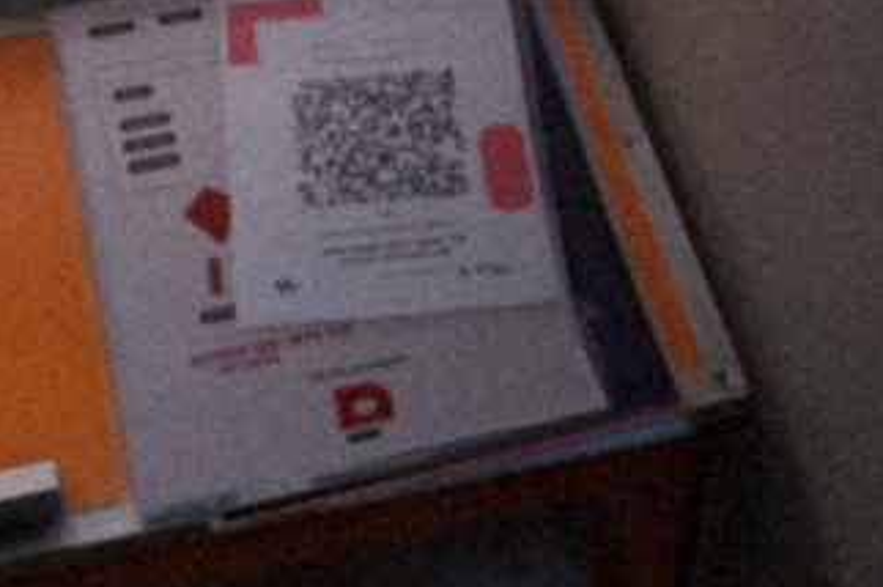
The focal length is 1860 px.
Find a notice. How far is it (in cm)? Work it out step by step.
Location: (363, 163)
Edges: (228, 160), (531, 135)
Size in the image = sqrt((531 - 228)**2 + (160 - 135)**2) = 304 px
Physical size ~ 14.7 cm
Distance from the camera = focal length * physical size / size in the image = 1860 * 14.7 / 304 = 89.9 cm
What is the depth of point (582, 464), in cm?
86.6
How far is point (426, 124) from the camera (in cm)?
91.1
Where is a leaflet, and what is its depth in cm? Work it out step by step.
Location: (193, 451)
Edges: (90, 265), (556, 180)
Size in the image = sqrt((556 - 90)**2 + (265 - 180)**2) = 474 px
Physical size ~ 22.2 cm
Distance from the camera = focal length * physical size / size in the image = 1860 * 22.2 / 474 = 87.1 cm
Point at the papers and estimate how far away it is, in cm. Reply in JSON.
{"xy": [667, 429], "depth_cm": 83.8}
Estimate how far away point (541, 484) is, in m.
0.870
